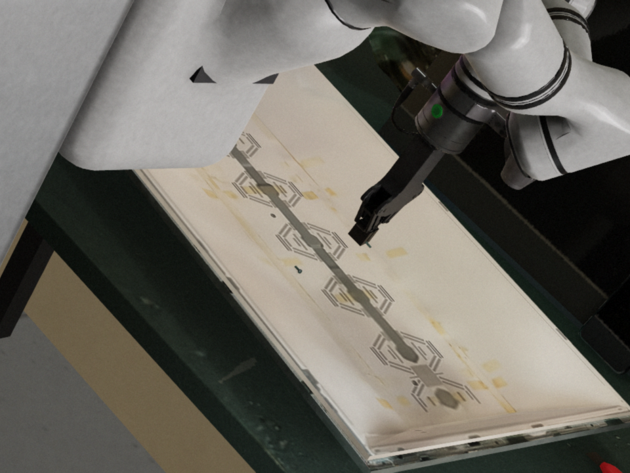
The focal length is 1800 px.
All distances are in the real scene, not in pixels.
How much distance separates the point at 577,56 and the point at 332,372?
40.1cm

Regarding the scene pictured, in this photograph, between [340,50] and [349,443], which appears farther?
[349,443]

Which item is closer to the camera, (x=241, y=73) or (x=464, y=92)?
(x=241, y=73)

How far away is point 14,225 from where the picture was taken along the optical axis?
56.30 inches

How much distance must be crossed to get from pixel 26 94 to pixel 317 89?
80.4 centimetres

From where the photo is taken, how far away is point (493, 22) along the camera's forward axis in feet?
4.07

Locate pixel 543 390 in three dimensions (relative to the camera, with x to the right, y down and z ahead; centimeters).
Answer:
(23.1, 15.6, 182.9)

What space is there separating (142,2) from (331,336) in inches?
19.83

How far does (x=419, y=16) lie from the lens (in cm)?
124.1

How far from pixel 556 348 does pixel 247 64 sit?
2.080 ft

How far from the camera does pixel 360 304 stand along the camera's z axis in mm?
1817

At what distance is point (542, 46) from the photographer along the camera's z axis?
134.3 centimetres

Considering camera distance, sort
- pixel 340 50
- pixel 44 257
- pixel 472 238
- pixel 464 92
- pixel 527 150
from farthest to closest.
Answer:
pixel 44 257, pixel 472 238, pixel 464 92, pixel 527 150, pixel 340 50

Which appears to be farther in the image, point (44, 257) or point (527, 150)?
point (44, 257)

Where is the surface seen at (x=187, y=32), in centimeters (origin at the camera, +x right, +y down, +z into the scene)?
(-9.7, -15.4, 136.0)

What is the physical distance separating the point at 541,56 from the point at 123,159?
1.108 ft

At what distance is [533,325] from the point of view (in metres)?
1.90

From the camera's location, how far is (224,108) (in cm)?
145.7

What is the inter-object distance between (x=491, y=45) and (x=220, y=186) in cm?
59.5

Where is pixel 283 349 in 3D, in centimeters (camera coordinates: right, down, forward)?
(-2.8, 10.2, 162.1)

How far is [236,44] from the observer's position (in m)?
1.36

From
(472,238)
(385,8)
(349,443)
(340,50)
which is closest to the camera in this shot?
(385,8)

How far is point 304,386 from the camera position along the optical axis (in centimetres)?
159.9
